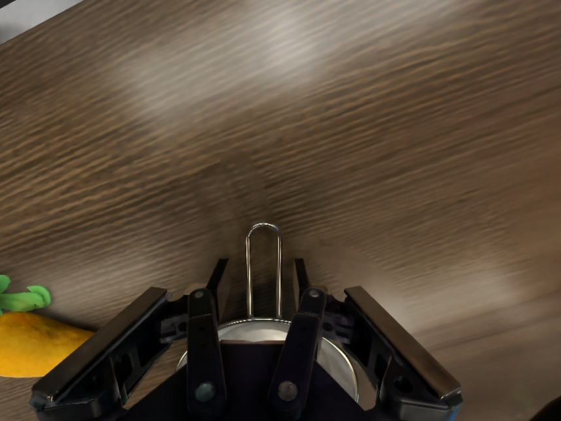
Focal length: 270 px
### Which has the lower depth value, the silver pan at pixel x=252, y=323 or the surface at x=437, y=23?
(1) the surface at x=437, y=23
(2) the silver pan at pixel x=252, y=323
(1)

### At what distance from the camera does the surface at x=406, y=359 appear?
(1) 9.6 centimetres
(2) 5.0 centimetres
(1)

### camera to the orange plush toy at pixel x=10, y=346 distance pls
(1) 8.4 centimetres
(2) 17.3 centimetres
(2)

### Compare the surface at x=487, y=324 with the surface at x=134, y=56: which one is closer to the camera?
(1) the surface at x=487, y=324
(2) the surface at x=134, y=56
(2)

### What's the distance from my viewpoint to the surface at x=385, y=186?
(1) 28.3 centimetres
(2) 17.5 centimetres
(2)

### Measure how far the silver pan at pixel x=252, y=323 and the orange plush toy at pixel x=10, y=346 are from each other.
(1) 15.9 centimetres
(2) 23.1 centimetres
(1)

